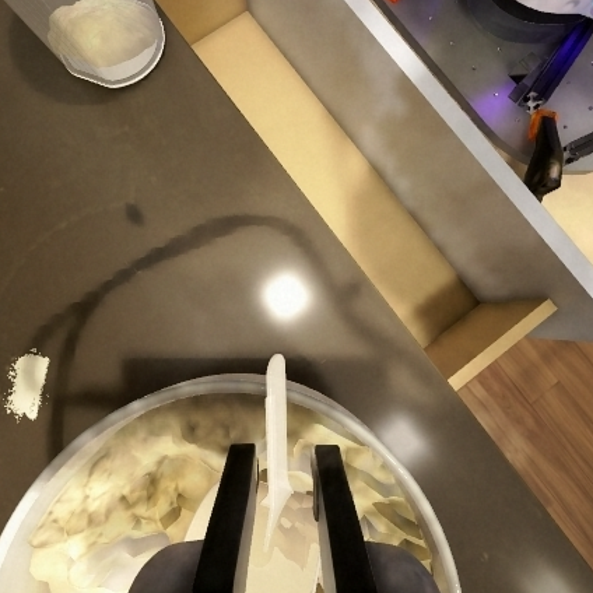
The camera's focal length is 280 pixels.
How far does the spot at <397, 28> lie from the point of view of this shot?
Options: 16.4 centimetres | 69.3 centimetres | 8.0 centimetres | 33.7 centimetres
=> 33.7 centimetres
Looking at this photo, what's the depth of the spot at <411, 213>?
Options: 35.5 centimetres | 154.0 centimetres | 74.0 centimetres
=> 35.5 centimetres
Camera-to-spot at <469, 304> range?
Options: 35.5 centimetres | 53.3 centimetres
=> 35.5 centimetres
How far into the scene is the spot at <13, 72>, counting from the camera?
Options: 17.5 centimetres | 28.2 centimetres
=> 17.5 centimetres
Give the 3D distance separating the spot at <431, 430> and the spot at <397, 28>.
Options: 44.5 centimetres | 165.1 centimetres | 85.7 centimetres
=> 44.5 centimetres
